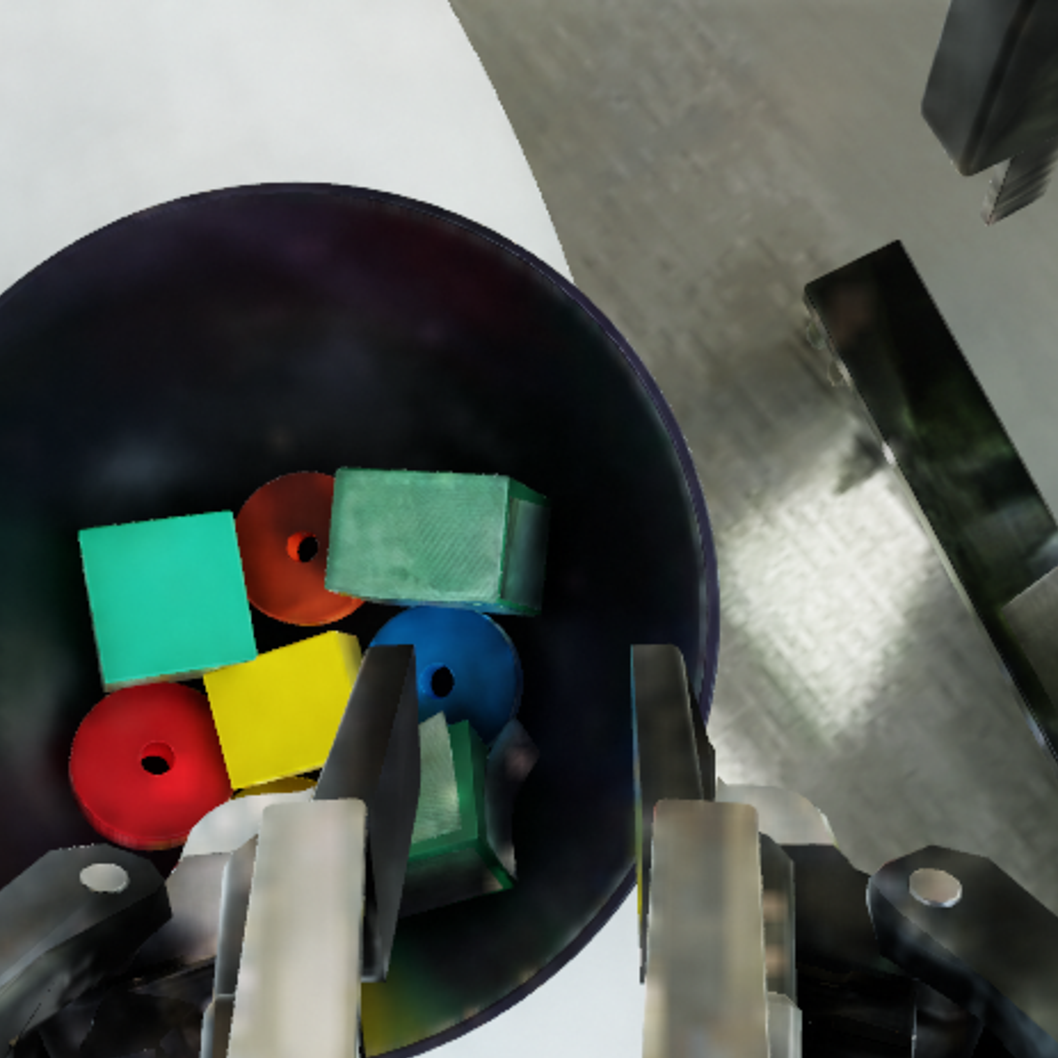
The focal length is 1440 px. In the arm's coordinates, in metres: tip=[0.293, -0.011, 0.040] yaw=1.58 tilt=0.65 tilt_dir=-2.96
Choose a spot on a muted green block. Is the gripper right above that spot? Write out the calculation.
Muted green block: at (503, 522)
Spot straight below the gripper: (611, 746)
Error right in the image ≈ -0.019 m
Error up in the image ≈ 0.044 m
Image right, in the arm's axes = (cos(yaw), sin(yaw)) = (cos(1.58), sin(1.58)) = (-0.009, 1.000)
Image up, in the arm's axes = (-sin(yaw), cos(yaw)) = (-1.000, -0.009)
Move = error right × image right + error up × image up = -0.019 × (-0.009, 1.000) + 0.044 × (-1.000, -0.009) = (-0.044, -0.019) m
New position = tip + move = (0.293, -0.011) + (-0.044, -0.019) = (0.249, -0.030) m
Length of the move = √((-0.044)² + (-0.019)²) = 0.048 m
Lined up (within 0.02 m)? 0.048 ≥ 0.02, so no
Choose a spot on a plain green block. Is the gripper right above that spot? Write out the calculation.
Plain green block: at (188, 592)
Spot straight below the gripper: (611, 746)
Error right in the image ≈ -0.090 m
Error up in the image ≈ 0.033 m
Image right, in the arm's axes = (cos(yaw), sin(yaw)) = (cos(1.58), sin(1.58)) = (-0.009, 1.000)
Image up, in the arm's axes = (-sin(yaw), cos(yaw)) = (-1.000, -0.009)
Move = error right × image right + error up × image up = -0.090 × (-0.009, 1.000) + 0.033 × (-1.000, -0.009) = (-0.032, -0.090) m
New position = tip + move = (0.293, -0.011) + (-0.032, -0.090) = (0.261, -0.101) m
Length of the move = √((-0.032)² + (-0.090)²) = 0.096 m
Lined up (within 0.02 m)? 0.096 ≥ 0.02, so no
